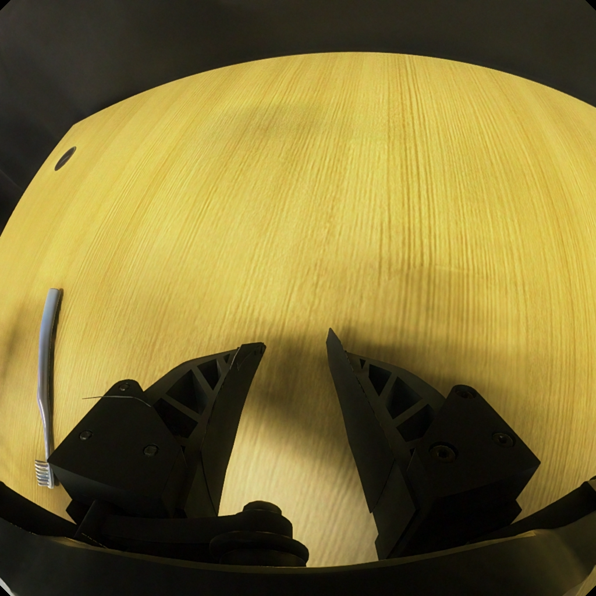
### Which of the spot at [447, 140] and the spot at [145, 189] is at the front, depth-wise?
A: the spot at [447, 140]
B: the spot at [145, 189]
A

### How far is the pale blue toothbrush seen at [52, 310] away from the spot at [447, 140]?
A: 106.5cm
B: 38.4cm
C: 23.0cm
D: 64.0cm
B

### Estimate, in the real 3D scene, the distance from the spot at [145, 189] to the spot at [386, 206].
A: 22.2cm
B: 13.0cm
A

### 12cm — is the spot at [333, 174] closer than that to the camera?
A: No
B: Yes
A

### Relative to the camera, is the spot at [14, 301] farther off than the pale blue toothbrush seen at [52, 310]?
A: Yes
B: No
A

